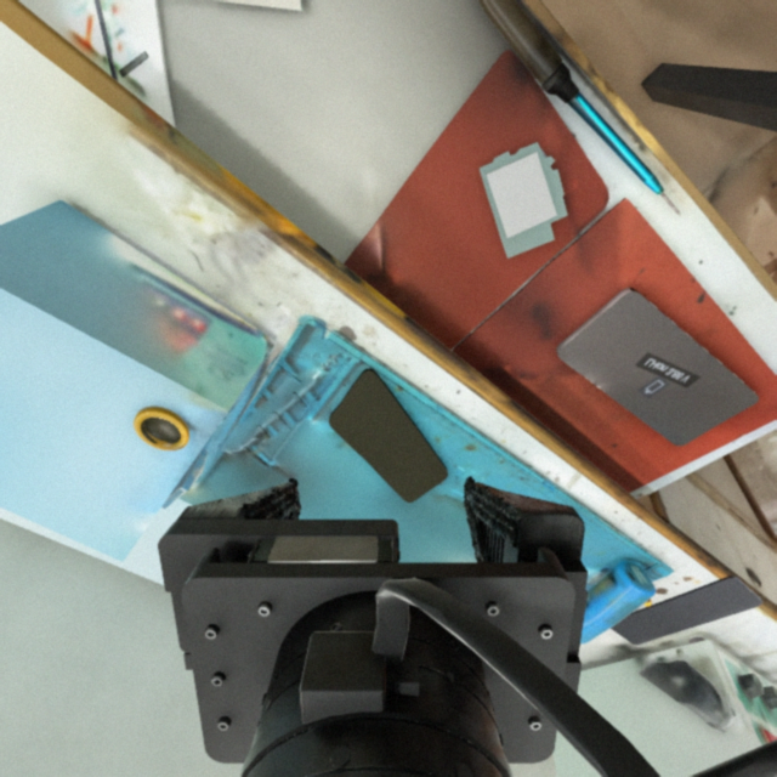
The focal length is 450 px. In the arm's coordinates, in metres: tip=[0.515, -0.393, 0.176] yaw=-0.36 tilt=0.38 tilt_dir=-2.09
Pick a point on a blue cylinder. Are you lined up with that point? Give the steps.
Blue cylinder: pixel (607, 603)
Where the gripper would land: (396, 344)
Error right in the image ≈ 0.224 m
Error up in the image ≈ -0.286 m
Image right, in the arm's axes = (cos(yaw), sin(yaw)) = (cos(-0.36), sin(-0.36)) = (0.936, -0.352)
Image up, in the arm's axes = (-sin(yaw), cos(yaw)) = (0.352, 0.936)
Move = error right * image right + error up * image up = 0.224 * (0.936, -0.352) + (-0.286) * (0.352, 0.936) = (0.109, -0.347) m
Target = tip + move = (0.515, -0.393) + (0.109, -0.347) = (0.624, -0.740) m
Distance to move = sqrt(0.109^2 + (-0.347)^2) = 0.364 m
Lined up (within 0.02 m)? 0.364 >= 0.02, so no
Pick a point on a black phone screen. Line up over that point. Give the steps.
Black phone screen: pixel (370, 412)
Where the gripper would land: (396, 344)
Error right in the image ≈ -0.020 m
Error up in the image ≈ -0.061 m
Image right, in the arm's axes = (cos(yaw), sin(yaw)) = (cos(-0.36), sin(-0.36)) = (0.936, -0.352)
Image up, in the arm's axes = (-sin(yaw), cos(yaw)) = (0.352, 0.936)
Move = error right * image right + error up * image up = -0.020 * (0.936, -0.352) + (-0.061) * (0.352, 0.936) = (-0.040, -0.050) m
Target = tip + move = (0.515, -0.393) + (-0.040, -0.050) = (0.475, -0.443) m
Distance to move = sqrt((-0.040)^2 + (-0.050)^2) = 0.064 m
Lined up before moving (within 0.02 m)? 0.064 >= 0.02, so no
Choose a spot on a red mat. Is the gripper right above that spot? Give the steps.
Red mat: pixel (421, 233)
Where the gripper would land: (396, 344)
Error right in the image ≈ 0.015 m
Error up in the image ≈ 0.067 m
Image right, in the arm's axes = (cos(yaw), sin(yaw)) = (cos(-0.36), sin(-0.36)) = (0.936, -0.352)
Image up, in the arm's axes = (-sin(yaw), cos(yaw)) = (0.352, 0.936)
Move = error right * image right + error up * image up = 0.015 * (0.936, -0.352) + 0.067 * (0.352, 0.936) = (0.038, 0.057) m
Target = tip + move = (0.515, -0.393) + (0.038, 0.057) = (0.553, -0.336) m
Distance to move = sqrt(0.038^2 + 0.057^2) = 0.069 m
Lined up (within 0.02 m)? 0.069 >= 0.02, so no
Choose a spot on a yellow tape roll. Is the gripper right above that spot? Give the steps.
Yellow tape roll: pixel (157, 434)
Where the gripper would land: (396, 344)
Error right in the image ≈ -0.145 m
Error up in the image ≈ -0.019 m
Image right, in the arm's axes = (cos(yaw), sin(yaw)) = (cos(-0.36), sin(-0.36)) = (0.936, -0.352)
Image up, in the arm's axes = (-sin(yaw), cos(yaw)) = (0.352, 0.936)
Move = error right * image right + error up * image up = -0.145 * (0.936, -0.352) + (-0.019) * (0.352, 0.936) = (-0.142, 0.033) m
Target = tip + move = (0.515, -0.393) + (-0.142, 0.033) = (0.373, -0.360) m
Distance to move = sqrt((-0.142)^2 + 0.033^2) = 0.146 m
Lined up (within 0.02 m)? 0.146 >= 0.02, so no
